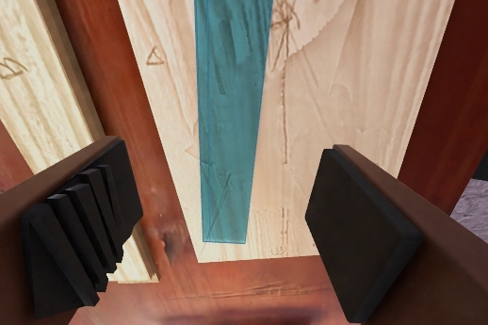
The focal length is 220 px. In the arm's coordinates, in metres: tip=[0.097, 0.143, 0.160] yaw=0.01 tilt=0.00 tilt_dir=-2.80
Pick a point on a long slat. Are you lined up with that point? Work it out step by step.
Long slat: pixel (91, 109)
Spot straight below the gripper: (230, 125)
Offset right in the image ≈ -0.080 m
Offset up in the image ≈ 0.003 m
Image right, in the arm's axes = (cos(yaw), sin(yaw)) = (cos(0.01), sin(0.01)) = (1.000, 0.010)
Image up, in the arm's axes = (-sin(yaw), cos(yaw)) = (-0.010, 1.000)
Move = offset right · image right + offset up · image up = -0.080 · (1.000, 0.010) + 0.003 · (-0.010, 1.000) = (-0.080, 0.002) m
Goal = tip + move = (0.097, 0.143) + (-0.080, 0.002) = (0.017, 0.145) m
Length of the move = √((-0.080)² + 0.002²) = 0.080 m
Lined up (within 0.02 m)? 0.080 ≥ 0.02, so no
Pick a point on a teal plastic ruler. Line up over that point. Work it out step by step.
Teal plastic ruler: pixel (221, 20)
Spot straight below the gripper: (230, 125)
Offset right in the image ≈ -0.005 m
Offset up in the image ≈ 0.045 m
Image right, in the arm's axes = (cos(yaw), sin(yaw)) = (cos(0.01), sin(0.01)) = (1.000, 0.010)
Image up, in the arm's axes = (-sin(yaw), cos(yaw)) = (-0.010, 1.000)
Move = offset right · image right + offset up · image up = -0.005 · (1.000, 0.010) + 0.045 · (-0.010, 1.000) = (-0.005, 0.045) m
Goal = tip + move = (0.097, 0.143) + (-0.005, 0.045) = (0.092, 0.188) m
Length of the move = √((-0.005)² + 0.045²) = 0.045 m
Already lined up (within 0.02 m)? 0.045 ≥ 0.02, so no
